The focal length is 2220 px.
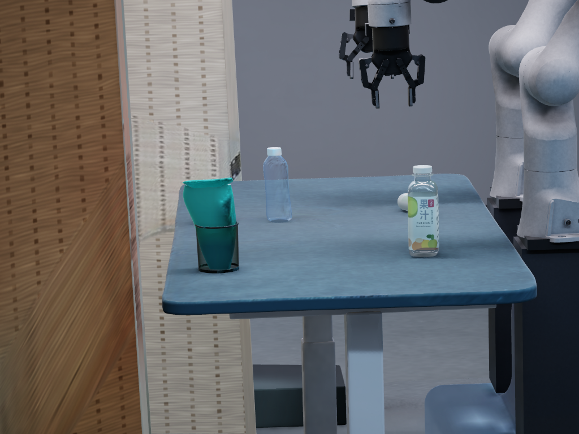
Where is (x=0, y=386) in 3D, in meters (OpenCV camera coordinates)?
(-0.508, 0.299, 3.911)

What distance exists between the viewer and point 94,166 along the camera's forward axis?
4096mm

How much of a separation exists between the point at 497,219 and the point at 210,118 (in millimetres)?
903

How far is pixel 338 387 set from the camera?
6102 mm

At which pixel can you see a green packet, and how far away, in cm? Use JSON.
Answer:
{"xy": [207, 198], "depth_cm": 441.4}

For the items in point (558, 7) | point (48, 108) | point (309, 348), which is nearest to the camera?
point (48, 108)

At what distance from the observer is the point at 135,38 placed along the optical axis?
559.5cm

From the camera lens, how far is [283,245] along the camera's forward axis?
15.367ft

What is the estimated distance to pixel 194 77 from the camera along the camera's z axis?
5.603 meters

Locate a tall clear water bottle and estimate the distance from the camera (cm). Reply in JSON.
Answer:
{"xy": [279, 176], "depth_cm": 492.9}

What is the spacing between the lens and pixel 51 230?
4.007 metres

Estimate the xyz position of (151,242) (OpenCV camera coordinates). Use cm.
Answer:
(-35.3, 6.4, 569.3)

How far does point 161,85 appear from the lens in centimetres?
561.2

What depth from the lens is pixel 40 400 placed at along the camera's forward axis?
4.009 metres

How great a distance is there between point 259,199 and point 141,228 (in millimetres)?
530

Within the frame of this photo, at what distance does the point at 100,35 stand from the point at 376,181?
1515 millimetres

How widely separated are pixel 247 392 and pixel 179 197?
67.1 cm

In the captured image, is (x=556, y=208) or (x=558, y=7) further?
(x=558, y=7)

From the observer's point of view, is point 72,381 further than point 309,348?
No
